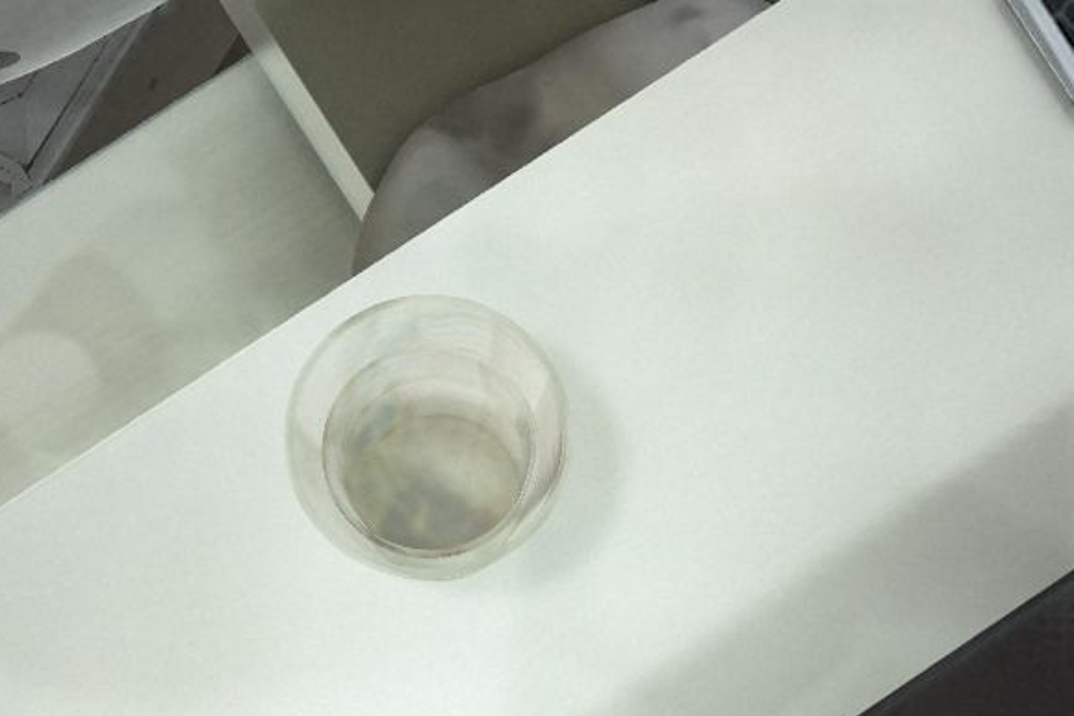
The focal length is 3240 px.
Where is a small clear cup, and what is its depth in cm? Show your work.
Location: (420, 470)
Endpoints: (354, 527), (507, 374)
Size in pixels = √((507 − 354)² + (527 − 374)²) = 216 px
Actual size ≈ 5.6 cm
Depth = focal length × actual size / size in pixels = 3240 × 5.6 / 216 = 84.0 cm
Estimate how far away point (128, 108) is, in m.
1.899
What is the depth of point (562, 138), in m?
1.076
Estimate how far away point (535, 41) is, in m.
1.107
